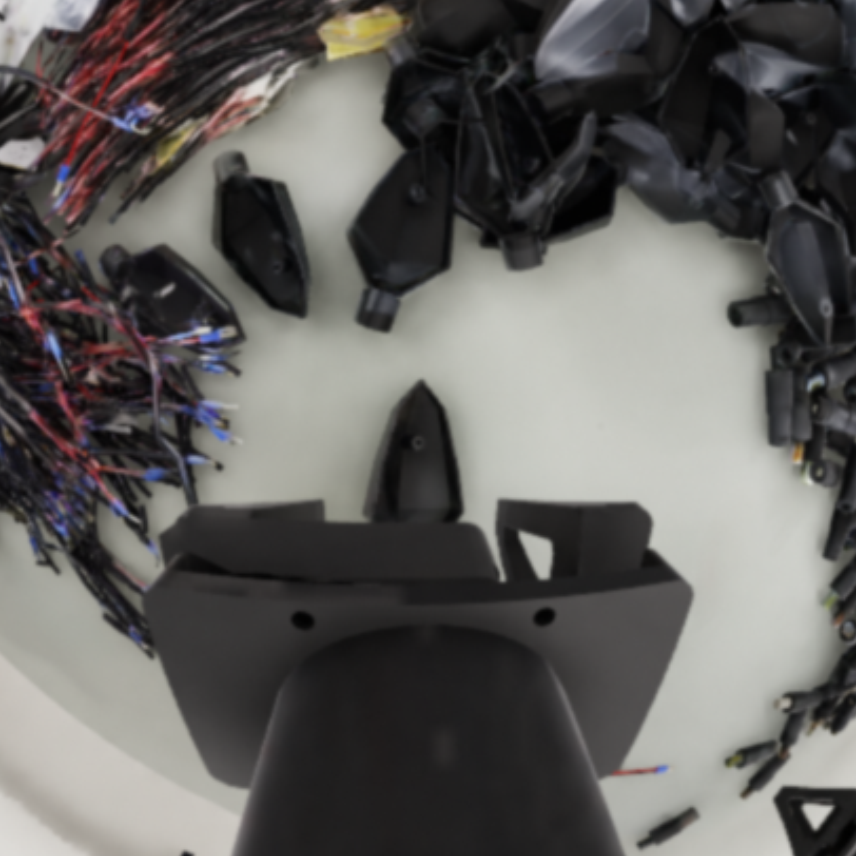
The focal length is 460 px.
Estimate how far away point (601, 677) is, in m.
0.071
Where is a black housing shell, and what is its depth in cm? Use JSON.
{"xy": [426, 488], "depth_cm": 20.9}
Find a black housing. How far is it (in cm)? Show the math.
Pixel: (378, 241)
Opposite edges: (345, 237), (453, 237)
Apparent span = 453 - 345 = 108 px
Physical span ≈ 4.7 cm
Distance from the camera = focal length × physical span / apparent span = 460 × 4.7 / 108 = 20.0 cm
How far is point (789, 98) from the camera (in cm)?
12.9
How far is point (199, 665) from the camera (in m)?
0.070
